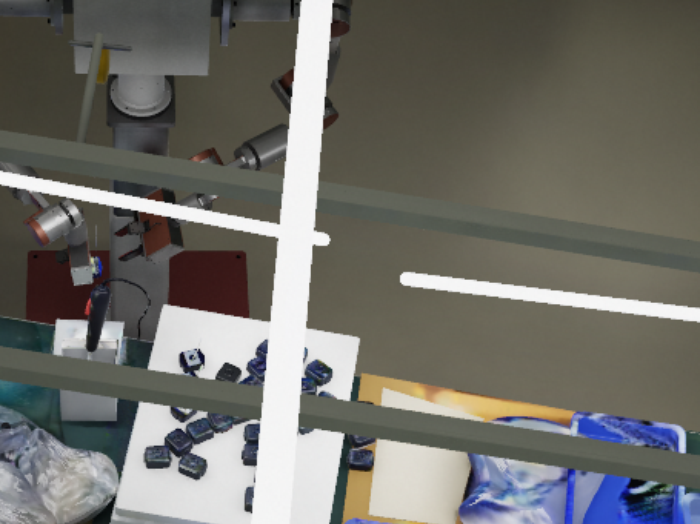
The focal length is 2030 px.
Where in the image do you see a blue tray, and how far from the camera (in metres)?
(622, 515), 4.578 metres

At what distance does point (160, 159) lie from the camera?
11.824 ft

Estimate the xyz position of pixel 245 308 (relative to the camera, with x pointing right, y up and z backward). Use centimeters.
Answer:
(-27.6, -12.2, -535.8)

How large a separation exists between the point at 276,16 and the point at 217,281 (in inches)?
49.03

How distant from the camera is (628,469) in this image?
329.7 centimetres

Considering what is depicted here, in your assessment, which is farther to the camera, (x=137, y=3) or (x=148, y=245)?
(x=148, y=245)

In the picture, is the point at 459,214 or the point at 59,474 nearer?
the point at 459,214

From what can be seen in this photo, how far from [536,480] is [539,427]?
0.436ft

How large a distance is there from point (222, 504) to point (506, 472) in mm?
666

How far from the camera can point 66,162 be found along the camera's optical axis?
3.595 meters

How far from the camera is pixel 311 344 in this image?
15.358 feet

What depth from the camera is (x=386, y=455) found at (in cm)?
462.3

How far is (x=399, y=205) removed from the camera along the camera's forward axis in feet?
11.769

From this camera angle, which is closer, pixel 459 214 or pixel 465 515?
pixel 459 214

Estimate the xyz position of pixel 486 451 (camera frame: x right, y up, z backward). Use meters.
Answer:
(0.224, -0.310, -3.308)

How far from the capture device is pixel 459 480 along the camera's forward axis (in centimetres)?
459.9

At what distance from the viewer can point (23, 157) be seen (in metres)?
3.601

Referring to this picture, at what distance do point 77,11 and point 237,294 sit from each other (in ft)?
4.374
